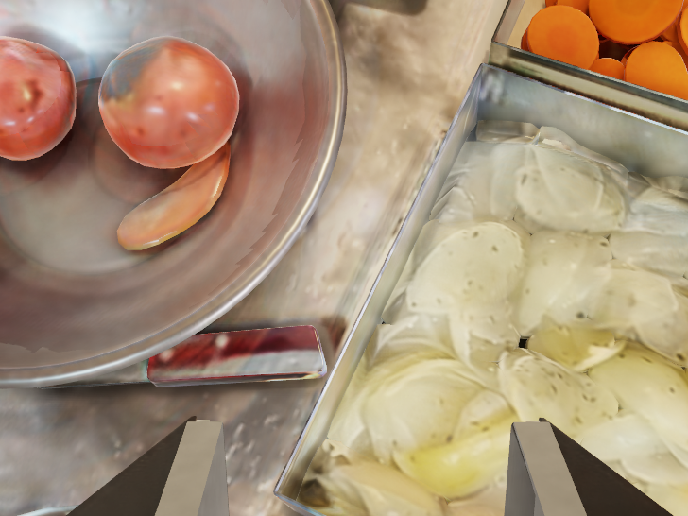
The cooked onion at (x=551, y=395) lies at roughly 35.5 cm from the camera.
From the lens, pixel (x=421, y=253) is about 39.1 cm away.
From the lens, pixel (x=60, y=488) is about 37.9 cm away.
